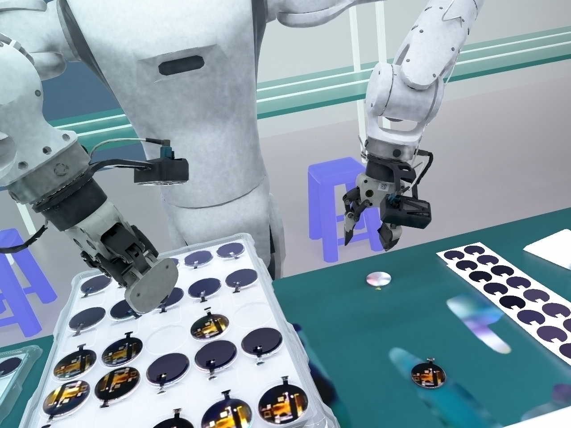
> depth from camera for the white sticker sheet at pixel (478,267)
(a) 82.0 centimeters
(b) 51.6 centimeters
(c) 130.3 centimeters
a
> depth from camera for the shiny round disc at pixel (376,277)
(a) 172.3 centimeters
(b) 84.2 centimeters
b
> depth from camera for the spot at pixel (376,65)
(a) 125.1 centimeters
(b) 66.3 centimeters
b
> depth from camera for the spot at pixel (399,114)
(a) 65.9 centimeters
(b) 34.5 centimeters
a
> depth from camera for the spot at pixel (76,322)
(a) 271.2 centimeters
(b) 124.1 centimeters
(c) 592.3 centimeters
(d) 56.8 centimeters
d
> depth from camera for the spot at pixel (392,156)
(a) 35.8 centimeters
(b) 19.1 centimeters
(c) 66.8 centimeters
c
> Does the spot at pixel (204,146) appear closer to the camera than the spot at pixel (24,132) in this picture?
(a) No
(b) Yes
a
